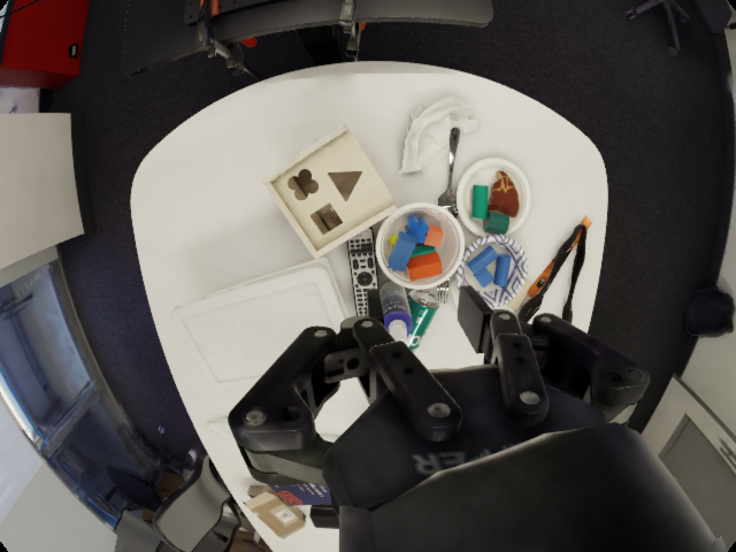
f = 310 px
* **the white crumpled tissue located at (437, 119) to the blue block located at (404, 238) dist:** 0.208 meters
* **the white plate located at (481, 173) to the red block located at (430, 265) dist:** 0.198 meters
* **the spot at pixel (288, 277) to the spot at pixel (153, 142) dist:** 1.334 meters
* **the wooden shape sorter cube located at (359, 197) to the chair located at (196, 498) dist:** 1.432 meters
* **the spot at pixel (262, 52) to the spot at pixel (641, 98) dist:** 1.919 meters
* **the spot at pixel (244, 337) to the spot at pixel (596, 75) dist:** 1.800 meters
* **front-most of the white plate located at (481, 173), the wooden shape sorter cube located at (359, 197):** the wooden shape sorter cube
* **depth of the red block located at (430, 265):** 0.532 meters
